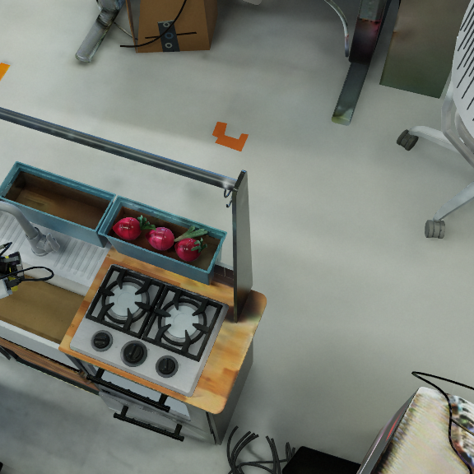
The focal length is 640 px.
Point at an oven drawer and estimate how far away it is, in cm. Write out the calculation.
Location: (144, 415)
Edges: (105, 402), (216, 442)
Size in pixels = √((216 − 105)² + (442 − 402)²) = 118 px
Actual size ≈ 33.4 cm
Depth = focal length × actual size ÷ size in pixels = 640 × 33.4 ÷ 118 = 181.2 cm
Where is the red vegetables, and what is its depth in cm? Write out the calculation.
Location: (191, 246)
Edges: (183, 238), (198, 256)
Size in pixels = √((198 − 183)² + (256 − 238)²) = 23 px
Actual size ≈ 5.1 cm
Depth = focal length × actual size ÷ size in pixels = 640 × 5.1 ÷ 23 = 141.9 cm
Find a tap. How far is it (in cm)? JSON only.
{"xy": [3, 206], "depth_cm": 136.7}
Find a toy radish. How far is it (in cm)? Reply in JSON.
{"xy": [127, 230], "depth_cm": 137.0}
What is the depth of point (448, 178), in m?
2.194
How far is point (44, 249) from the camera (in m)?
1.498
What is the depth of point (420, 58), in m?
2.219
